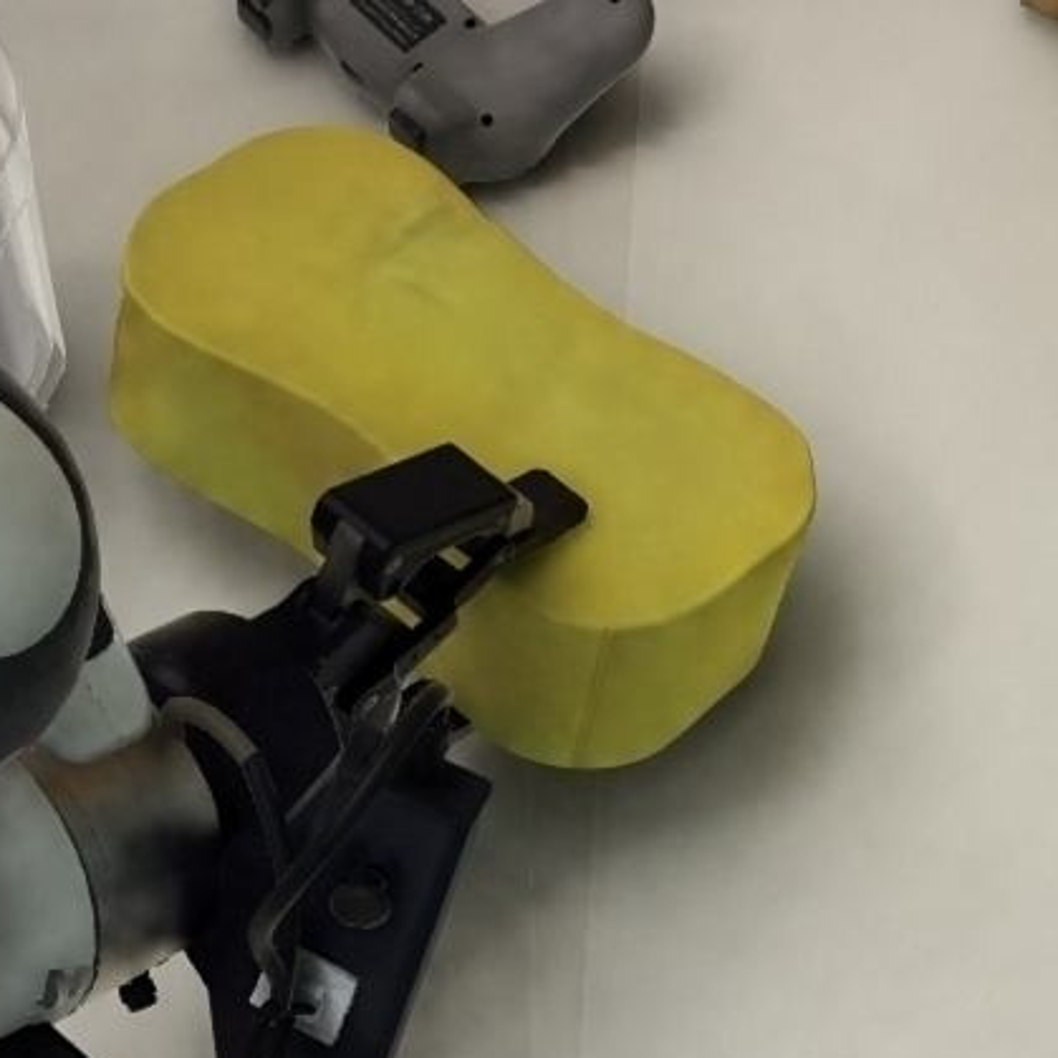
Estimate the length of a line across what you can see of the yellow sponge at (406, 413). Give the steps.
Actual span ≈ 23.2 cm
Edges: (136, 221), (757, 663)
Span in the image = √((757 - 136)² + (663 - 221)²) = 762 px
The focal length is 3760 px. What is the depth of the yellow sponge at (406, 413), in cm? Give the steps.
Distance from the camera = focal length × actual span / span in the image = 3760 × 23.2 / 762 = 114.5 cm
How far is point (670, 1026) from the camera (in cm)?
113.5
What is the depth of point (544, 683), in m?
1.103
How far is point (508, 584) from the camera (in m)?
1.085
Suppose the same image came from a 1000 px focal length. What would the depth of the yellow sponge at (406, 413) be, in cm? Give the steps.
Distance from the camera = focal length × actual span / span in the image = 1000 × 23.2 / 762 = 30.4 cm
